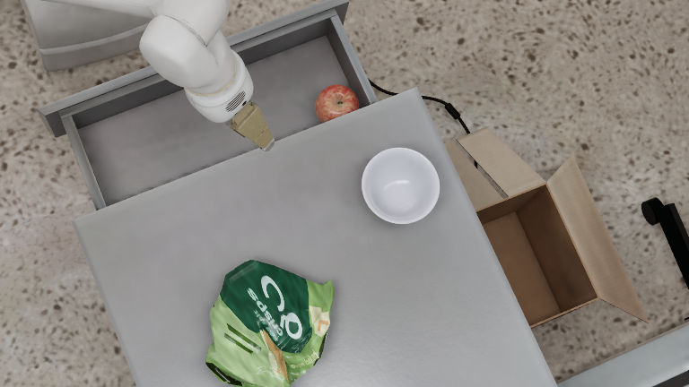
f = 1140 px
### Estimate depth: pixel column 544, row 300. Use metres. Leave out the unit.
2.63

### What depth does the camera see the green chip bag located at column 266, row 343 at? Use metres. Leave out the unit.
1.70

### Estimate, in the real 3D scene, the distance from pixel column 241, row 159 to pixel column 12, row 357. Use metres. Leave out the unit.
0.96

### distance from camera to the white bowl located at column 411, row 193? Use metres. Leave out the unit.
1.83

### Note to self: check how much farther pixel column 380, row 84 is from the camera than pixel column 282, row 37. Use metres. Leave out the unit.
0.68

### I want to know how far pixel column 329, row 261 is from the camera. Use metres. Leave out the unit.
1.81

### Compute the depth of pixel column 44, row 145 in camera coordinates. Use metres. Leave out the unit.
2.61

